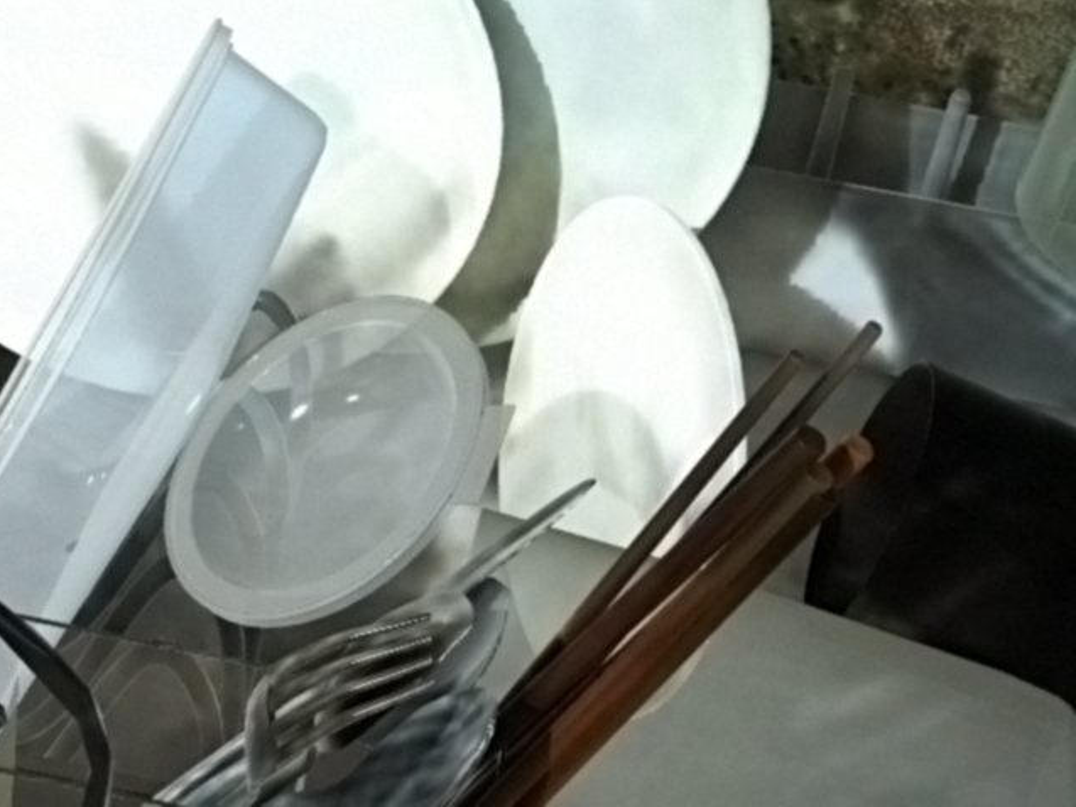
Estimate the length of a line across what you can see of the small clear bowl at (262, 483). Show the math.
True span ≈ 9.6 cm
Edges: (182, 587), (470, 337)
Span in pixels = sqrt((470 - 182)^2 + (587 - 337)^2) = 381 px
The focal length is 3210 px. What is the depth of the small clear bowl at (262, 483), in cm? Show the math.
Depth = focal length * true span / span in pixels = 3210 * 9.6 / 381 = 80.9 cm
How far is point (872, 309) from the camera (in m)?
1.08
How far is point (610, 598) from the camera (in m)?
0.78
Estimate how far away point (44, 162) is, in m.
1.01
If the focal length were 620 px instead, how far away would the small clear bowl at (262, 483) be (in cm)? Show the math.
Depth = focal length * true span / span in pixels = 620 * 9.6 / 381 = 15.6 cm
